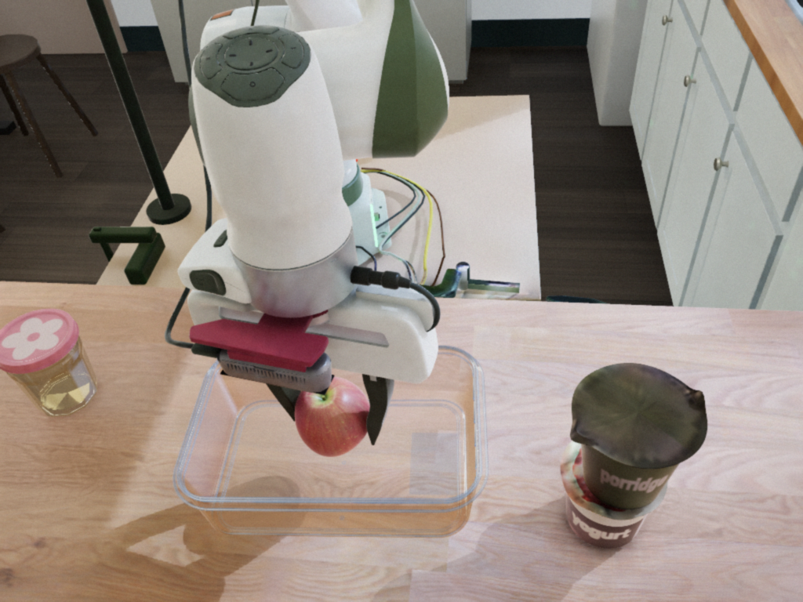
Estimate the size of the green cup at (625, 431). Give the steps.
True span ≈ 11.0 cm
Endpoints: (584, 478), (674, 376)
Span in the image = sqrt((674 - 584)^2 + (478 - 376)^2) = 136 px
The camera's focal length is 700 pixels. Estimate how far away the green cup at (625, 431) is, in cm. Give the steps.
Depth = focal length * true span / span in the image = 700 * 11.0 / 136 = 56.6 cm
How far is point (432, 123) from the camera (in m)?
0.51
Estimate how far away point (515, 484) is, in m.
0.68
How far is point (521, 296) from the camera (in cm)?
105.8
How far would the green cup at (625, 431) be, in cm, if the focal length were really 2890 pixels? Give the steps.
Depth = focal length * true span / span in the image = 2890 * 11.0 / 136 = 233.8 cm
